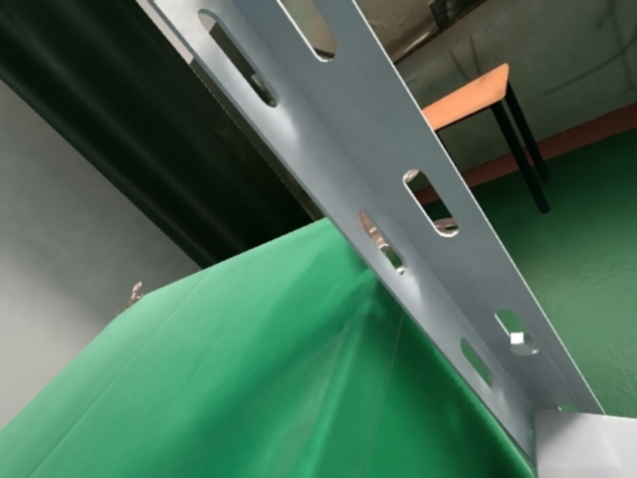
sensor-to-spot at 424,195 distance - 163.1 cm
proximity winner the spot at 35,298 vs the spot at 615,240 - the spot at 615,240
the spot at 420,94 range from camera - 132.8 cm
